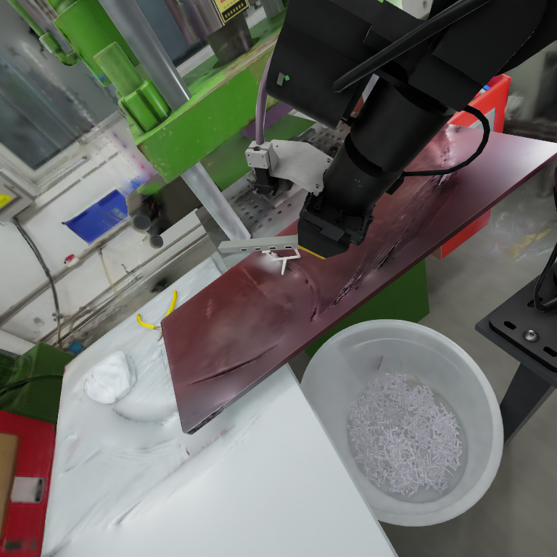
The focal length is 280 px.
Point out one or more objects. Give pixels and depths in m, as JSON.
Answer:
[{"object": "grey bar", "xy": [270, 244], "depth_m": 0.390}, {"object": "white rag", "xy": [112, 373], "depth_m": 0.573}]

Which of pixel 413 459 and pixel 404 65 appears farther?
pixel 413 459

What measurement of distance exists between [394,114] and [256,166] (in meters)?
0.120

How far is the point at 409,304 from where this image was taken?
97.4 cm

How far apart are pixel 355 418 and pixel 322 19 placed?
98.0cm

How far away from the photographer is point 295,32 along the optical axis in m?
0.176

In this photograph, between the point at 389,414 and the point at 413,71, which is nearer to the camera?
the point at 413,71

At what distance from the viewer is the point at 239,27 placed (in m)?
0.441

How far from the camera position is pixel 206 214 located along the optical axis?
28.36 inches

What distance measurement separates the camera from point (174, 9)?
410 mm

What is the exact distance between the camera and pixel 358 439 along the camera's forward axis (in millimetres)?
895

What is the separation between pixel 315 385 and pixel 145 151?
26.89 inches

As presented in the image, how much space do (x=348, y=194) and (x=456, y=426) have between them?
0.882 metres

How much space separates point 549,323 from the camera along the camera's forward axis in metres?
0.263

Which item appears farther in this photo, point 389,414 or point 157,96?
point 389,414

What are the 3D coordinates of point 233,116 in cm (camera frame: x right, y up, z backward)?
(-6.5, 23.6, -41.4)

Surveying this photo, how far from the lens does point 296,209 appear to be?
57.0 centimetres

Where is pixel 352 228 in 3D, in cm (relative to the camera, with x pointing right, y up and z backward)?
(7.0, 4.7, -26.6)
